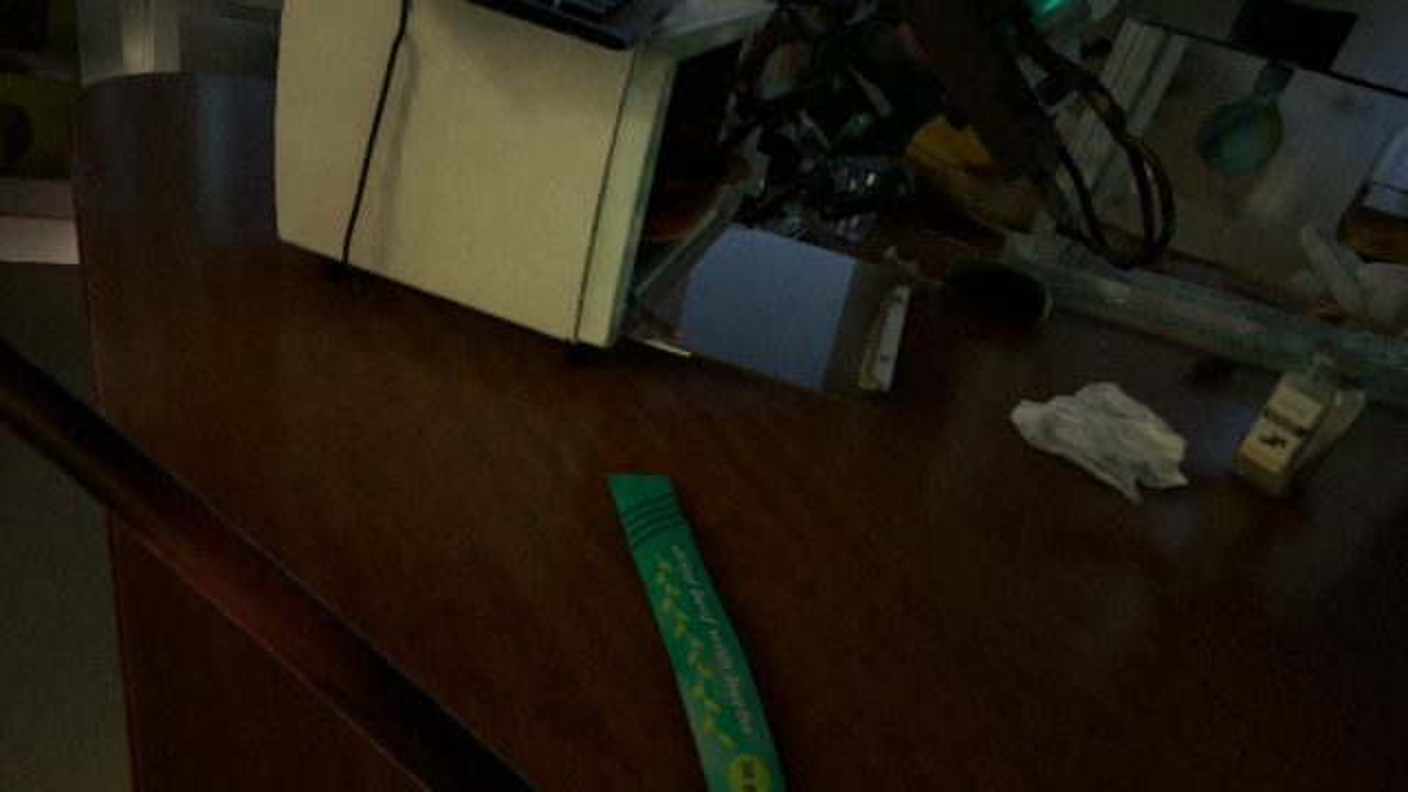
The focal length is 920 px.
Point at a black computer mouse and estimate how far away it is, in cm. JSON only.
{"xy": [1002, 291], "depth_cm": 84.2}
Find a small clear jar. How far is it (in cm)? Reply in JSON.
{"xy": [1281, 425], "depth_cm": 64.7}
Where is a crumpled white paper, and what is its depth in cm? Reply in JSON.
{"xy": [1107, 447], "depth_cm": 63.8}
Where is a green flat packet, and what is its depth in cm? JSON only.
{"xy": [735, 731], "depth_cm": 34.8}
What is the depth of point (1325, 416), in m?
0.624
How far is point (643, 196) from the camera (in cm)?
51.1
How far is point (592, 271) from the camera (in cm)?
52.6
